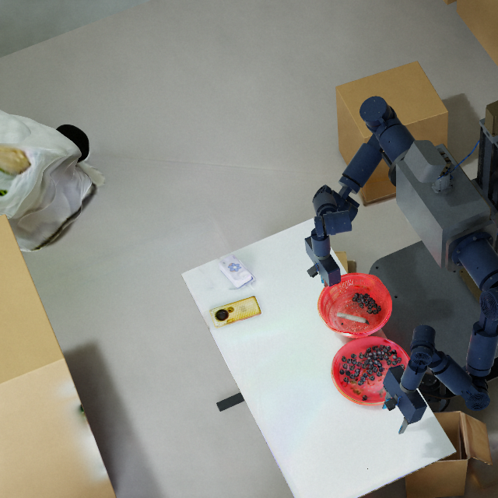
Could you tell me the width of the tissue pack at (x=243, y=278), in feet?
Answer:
0.2
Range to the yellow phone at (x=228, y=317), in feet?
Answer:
15.2
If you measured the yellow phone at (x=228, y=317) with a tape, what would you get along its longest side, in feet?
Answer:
0.5
